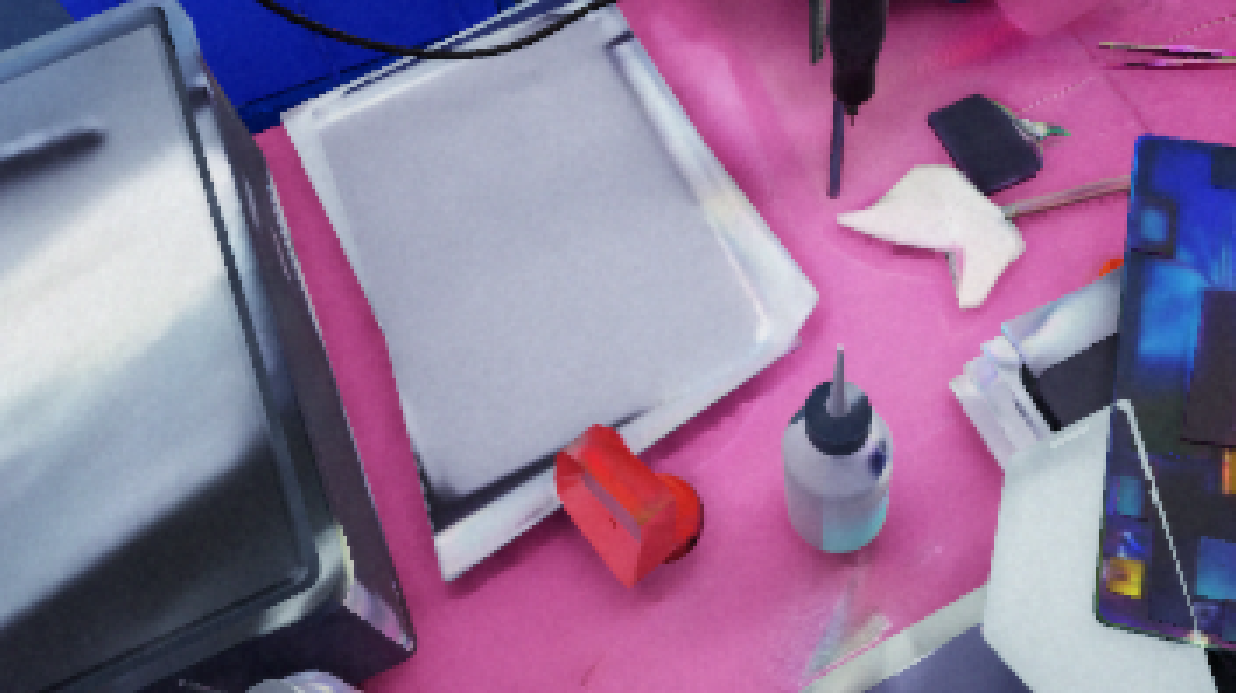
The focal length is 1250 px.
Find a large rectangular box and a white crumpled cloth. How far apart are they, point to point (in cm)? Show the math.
Large rectangular box: pixel (327, 617), depth ≈ 51.6 cm
White crumpled cloth: pixel (978, 253), depth ≈ 67.6 cm
Offset in the image plane ≈ 34.2 cm
Depth offset = 67.6 - 51.6 = 16.0 cm
Distance = sqrt(offset in the image plane^2 + depth offset^2) = sqrt(34.2^2 + 16.0^2) = 37.8 cm
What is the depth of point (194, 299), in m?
0.570
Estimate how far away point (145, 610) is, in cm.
49.9
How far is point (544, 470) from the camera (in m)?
0.623
